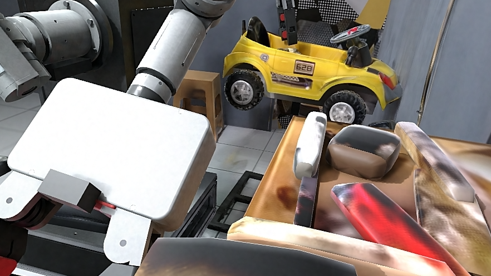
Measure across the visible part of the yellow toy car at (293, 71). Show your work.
Real span ~ 69.5 cm
Edges: (223, 66), (397, 79)
Span in pixels = sqrt((397 - 223)**2 + (79 - 66)**2) = 174 px
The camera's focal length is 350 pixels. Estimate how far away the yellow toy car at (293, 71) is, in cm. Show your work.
Depth = focal length * real span / span in pixels = 350 * 69.5 / 174 = 139.8 cm
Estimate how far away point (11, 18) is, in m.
0.61
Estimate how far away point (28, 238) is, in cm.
104.1
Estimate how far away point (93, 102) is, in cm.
36.2
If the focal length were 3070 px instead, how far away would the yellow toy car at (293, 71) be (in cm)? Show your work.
Depth = focal length * real span / span in pixels = 3070 * 69.5 / 174 = 1226.2 cm
